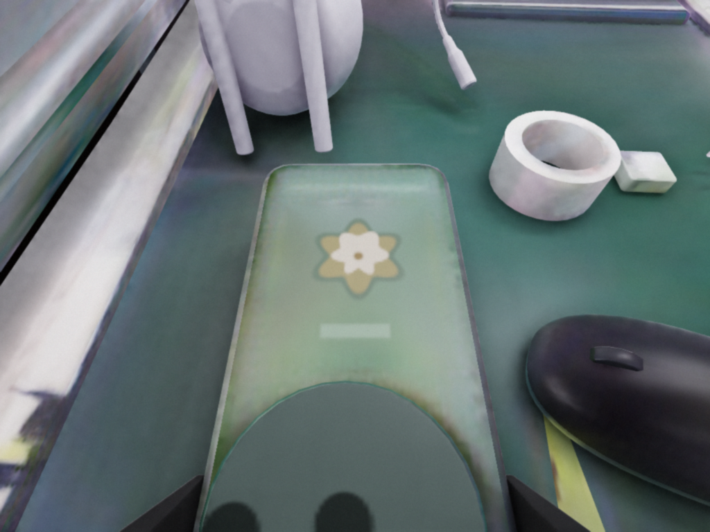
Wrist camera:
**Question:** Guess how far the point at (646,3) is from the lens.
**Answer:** Approx. 12.7 inches.

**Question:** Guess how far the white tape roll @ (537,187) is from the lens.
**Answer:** Approx. 7.1 inches.

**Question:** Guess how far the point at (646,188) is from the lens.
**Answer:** Approx. 8.0 inches.

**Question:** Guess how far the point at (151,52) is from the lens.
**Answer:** Approx. 37.3 inches.

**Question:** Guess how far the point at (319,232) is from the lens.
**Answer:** Approx. 5.3 inches.

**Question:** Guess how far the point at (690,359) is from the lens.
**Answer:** Approx. 4.8 inches.

